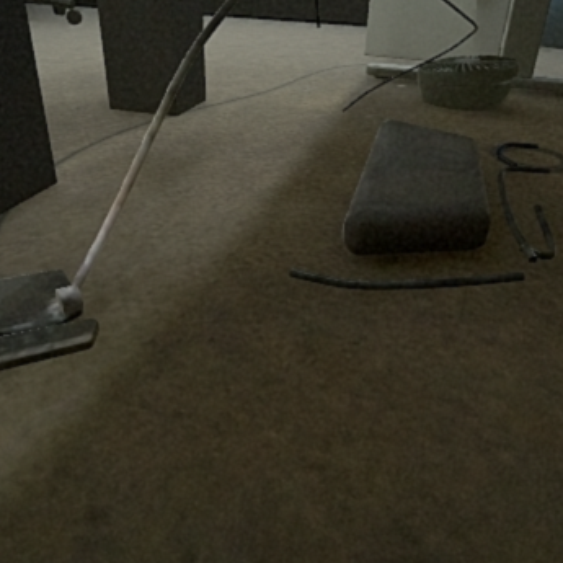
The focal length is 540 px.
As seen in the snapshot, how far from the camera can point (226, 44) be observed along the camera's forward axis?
1.809 m

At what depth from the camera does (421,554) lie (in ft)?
0.953

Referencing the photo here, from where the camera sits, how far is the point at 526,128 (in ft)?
3.338

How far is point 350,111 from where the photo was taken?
42.59 inches

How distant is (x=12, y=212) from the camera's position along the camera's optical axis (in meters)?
0.629

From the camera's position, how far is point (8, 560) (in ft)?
0.924

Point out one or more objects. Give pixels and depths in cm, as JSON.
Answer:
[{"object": "dark grey slab", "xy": [402, 175], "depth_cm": 62.8}]

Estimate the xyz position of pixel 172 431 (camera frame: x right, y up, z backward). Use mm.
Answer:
(-70, -96, -356)

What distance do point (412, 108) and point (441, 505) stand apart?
3.151ft

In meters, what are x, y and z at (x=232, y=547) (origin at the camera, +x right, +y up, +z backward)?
(-0.026, -0.138, -0.291)

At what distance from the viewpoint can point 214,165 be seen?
78.7 centimetres

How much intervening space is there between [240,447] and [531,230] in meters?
0.455

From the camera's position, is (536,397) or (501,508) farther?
(536,397)

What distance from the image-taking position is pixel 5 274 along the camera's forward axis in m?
0.513

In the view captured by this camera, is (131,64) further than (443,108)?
No

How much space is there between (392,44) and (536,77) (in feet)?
1.721

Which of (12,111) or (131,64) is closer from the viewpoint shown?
(12,111)

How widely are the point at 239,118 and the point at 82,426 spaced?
2.526 ft
